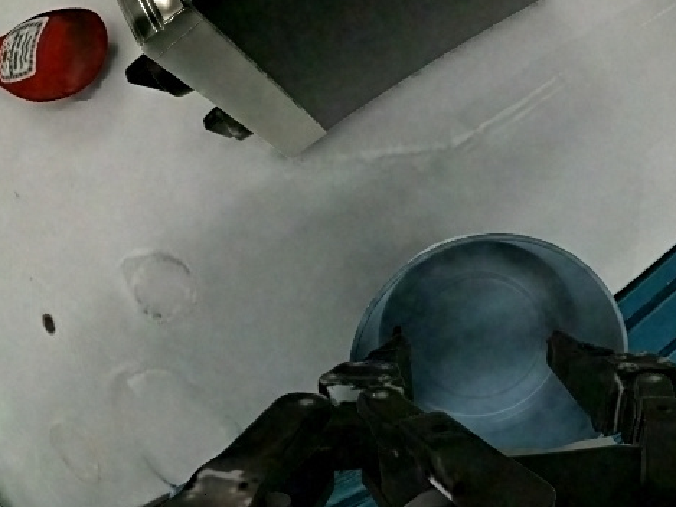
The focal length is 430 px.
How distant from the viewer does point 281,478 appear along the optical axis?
7.6 cm

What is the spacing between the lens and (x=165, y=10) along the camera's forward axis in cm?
10.1

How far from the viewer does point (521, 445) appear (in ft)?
0.571

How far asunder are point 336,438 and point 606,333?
12.3 centimetres

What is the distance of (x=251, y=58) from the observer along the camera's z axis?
0.482ft

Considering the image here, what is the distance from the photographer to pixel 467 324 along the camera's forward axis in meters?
0.196

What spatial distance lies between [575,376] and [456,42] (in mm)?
222

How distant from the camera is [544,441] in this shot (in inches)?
6.57

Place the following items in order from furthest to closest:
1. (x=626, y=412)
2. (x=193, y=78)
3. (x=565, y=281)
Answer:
(x=565, y=281) → (x=193, y=78) → (x=626, y=412)

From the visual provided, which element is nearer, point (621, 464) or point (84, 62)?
point (621, 464)

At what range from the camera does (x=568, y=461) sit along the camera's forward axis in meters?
0.070

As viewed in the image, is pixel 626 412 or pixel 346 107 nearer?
pixel 626 412

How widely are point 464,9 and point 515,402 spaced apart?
0.216m

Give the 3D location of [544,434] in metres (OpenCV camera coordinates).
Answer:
(0.093, 0.086, 0.171)

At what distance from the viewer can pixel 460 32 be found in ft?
0.788

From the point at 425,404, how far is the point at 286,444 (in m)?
0.139

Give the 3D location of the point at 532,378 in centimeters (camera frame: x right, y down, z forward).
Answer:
(9.6, 6.4, 19.4)
